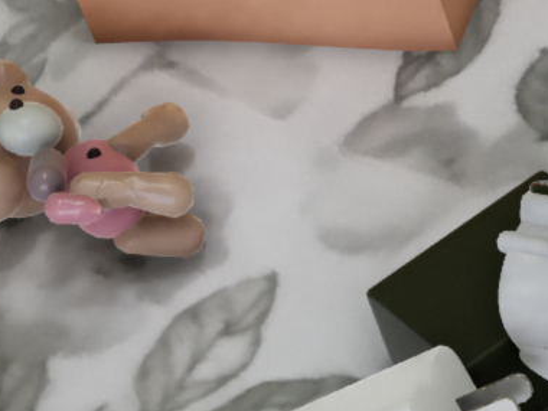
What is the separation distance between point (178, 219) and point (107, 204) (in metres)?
0.022

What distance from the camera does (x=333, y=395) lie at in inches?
31.29

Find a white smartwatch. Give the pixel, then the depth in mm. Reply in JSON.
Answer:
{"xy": [535, 286], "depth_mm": 779}

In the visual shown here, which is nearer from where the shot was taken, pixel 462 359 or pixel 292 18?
pixel 462 359

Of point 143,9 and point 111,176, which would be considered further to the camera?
point 143,9

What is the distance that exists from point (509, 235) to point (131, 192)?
0.374ft

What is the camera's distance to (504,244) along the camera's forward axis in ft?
2.588

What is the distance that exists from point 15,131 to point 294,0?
3.27 inches

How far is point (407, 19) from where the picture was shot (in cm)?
91.4

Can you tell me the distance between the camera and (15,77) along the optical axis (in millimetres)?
908

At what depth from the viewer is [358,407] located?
775mm

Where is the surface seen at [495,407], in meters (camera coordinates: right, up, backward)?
(0.046, -0.042, -0.765)

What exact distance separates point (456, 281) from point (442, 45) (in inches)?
4.59

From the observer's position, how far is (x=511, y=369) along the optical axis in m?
0.799

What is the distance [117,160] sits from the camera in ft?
2.882

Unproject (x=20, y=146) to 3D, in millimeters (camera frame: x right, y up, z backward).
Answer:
(-61, 14, -888)

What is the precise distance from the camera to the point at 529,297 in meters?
0.780

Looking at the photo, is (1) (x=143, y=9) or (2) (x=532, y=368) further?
(1) (x=143, y=9)
